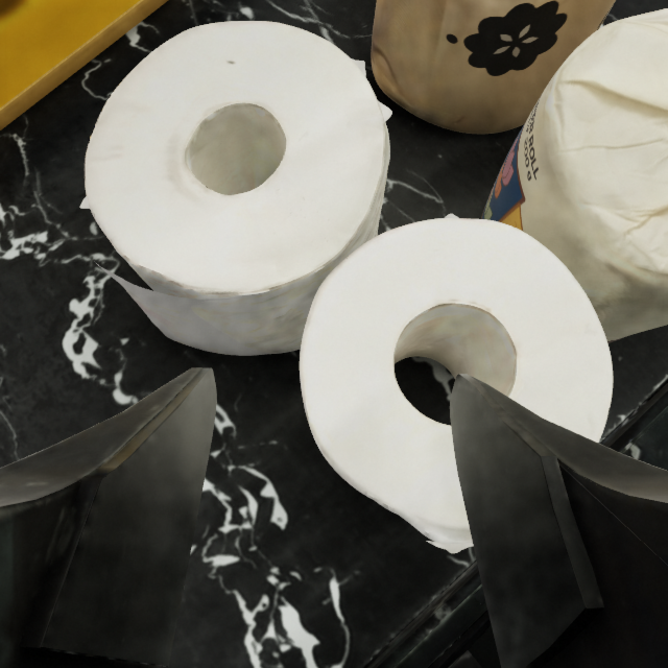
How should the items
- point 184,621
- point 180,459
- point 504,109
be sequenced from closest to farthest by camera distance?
1. point 180,459
2. point 184,621
3. point 504,109

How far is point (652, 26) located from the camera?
196 millimetres

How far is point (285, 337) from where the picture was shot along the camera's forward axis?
267 mm

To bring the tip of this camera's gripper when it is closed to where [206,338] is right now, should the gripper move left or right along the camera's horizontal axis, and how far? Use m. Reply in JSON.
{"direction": "left", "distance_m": 0.060}

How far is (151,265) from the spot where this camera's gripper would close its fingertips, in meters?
0.096

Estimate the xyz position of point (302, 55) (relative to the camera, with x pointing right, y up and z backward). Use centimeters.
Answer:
(-1.2, 10.5, -22.2)

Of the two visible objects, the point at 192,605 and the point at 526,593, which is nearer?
the point at 526,593

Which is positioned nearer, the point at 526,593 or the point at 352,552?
the point at 526,593

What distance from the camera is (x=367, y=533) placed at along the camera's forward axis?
0.921 ft

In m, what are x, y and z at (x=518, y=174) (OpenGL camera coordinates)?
(0.073, 0.063, -0.232)

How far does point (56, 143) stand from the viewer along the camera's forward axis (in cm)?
32.8

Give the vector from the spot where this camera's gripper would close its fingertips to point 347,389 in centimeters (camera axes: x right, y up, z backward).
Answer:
(0.3, -1.0, -5.3)

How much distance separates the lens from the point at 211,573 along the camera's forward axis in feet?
0.913

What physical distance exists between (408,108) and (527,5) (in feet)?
0.318

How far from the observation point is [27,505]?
6.5 centimetres

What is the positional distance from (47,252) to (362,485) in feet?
0.738

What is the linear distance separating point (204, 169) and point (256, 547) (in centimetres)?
17.4

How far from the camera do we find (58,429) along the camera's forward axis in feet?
0.965

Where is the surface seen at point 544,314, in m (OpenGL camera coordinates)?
(0.071, 0.007, -0.200)

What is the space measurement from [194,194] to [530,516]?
0.162m

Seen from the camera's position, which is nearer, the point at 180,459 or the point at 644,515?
the point at 644,515

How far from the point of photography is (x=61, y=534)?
0.073 meters

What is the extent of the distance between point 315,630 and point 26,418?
0.175 metres

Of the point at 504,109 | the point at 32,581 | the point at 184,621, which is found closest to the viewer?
the point at 32,581

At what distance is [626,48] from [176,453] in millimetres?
192

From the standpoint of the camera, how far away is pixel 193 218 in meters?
0.209

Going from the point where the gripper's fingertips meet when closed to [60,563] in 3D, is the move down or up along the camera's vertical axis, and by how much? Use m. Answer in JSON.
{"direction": "down", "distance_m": 0.019}
